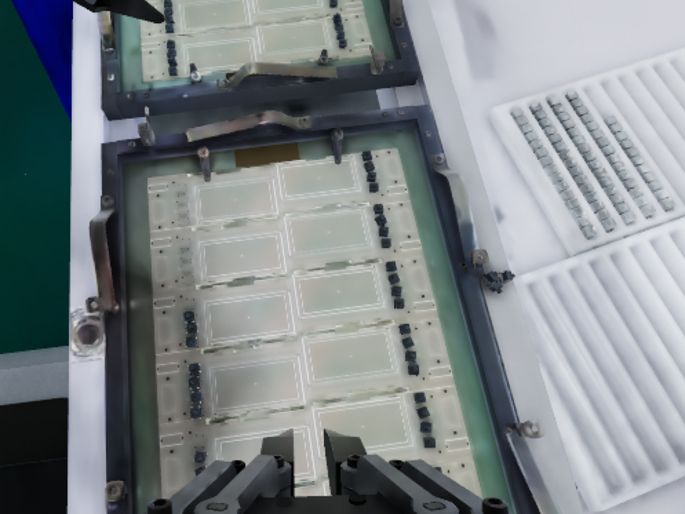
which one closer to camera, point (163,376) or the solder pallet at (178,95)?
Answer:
Pretty sure it's point (163,376).
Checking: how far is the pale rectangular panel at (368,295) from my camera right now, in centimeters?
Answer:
32.0 centimeters or so.
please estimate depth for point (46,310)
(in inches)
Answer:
Close to 38.8 inches.
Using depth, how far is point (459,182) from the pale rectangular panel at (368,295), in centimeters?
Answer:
About 9.6 centimeters, straight-line.
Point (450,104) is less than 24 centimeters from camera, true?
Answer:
nope
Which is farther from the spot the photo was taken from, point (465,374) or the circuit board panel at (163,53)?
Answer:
That's the circuit board panel at (163,53).
